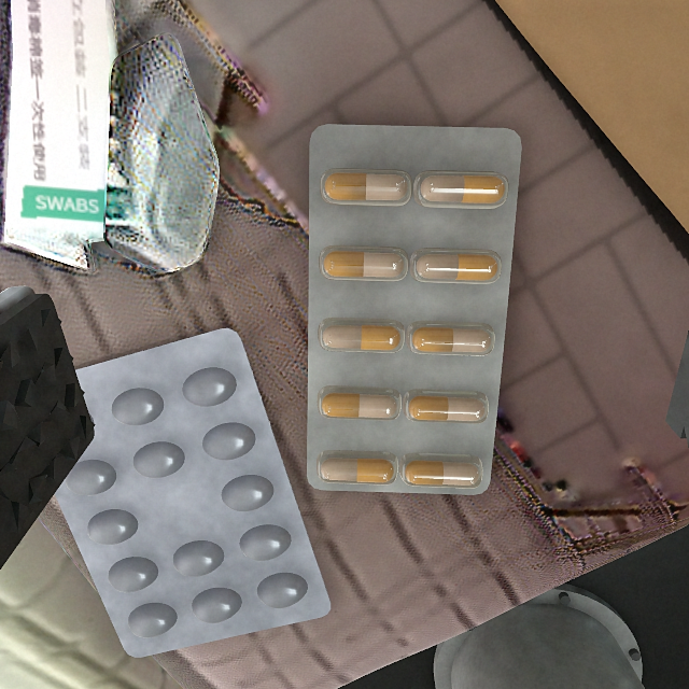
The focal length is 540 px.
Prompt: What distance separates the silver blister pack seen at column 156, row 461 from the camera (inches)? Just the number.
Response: 6.3

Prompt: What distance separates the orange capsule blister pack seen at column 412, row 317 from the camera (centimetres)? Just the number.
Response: 15.1

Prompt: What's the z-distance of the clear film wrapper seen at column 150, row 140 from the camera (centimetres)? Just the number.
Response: 14.0

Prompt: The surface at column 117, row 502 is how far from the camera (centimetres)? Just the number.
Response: 16.8

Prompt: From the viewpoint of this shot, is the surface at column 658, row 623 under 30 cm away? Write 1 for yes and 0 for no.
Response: 0

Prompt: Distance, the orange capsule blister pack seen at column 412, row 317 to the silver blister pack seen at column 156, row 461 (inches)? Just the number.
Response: 3.4

